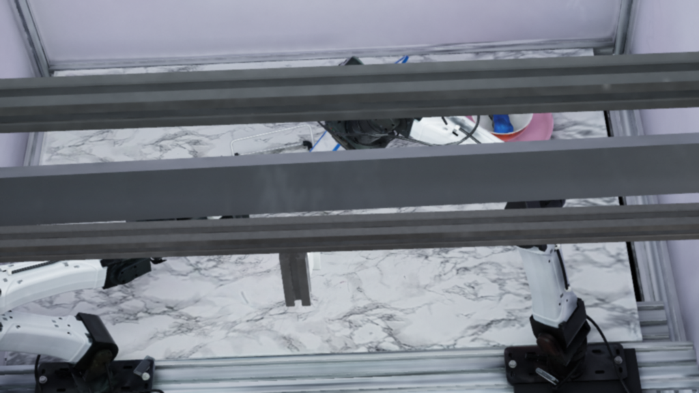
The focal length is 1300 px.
Q: Please tell me the depth of the whiteboard stand at [306, 144] as seen from the camera. (in m)
A: Looks like 2.52 m.
Q: Could you estimate how far the surface at [325, 177] is from the camera (m)?
A: About 1.46 m.
Q: Say the depth of the surface at [441, 331]. (in m)
A: Around 2.25 m.
Q: Can you tell how far the surface at [259, 106] is from the camera (m)?
A: I'd estimate 1.29 m.
Q: What's the range from the camera to the surface at [31, 79] (m)?
A: The camera is 1.29 m from the surface at [31, 79].
Q: Camera distance of the surface at [484, 51] (m)?
A: 2.67 m or so.
Q: From where this photo was taken, how far away is the surface at [573, 129] (m)?
A: The surface at [573, 129] sits about 2.51 m away.
Q: For the log: distance between the surface at [259, 106] and the whiteboard stand at [306, 144] (m)?
A: Straight line: 1.23 m.
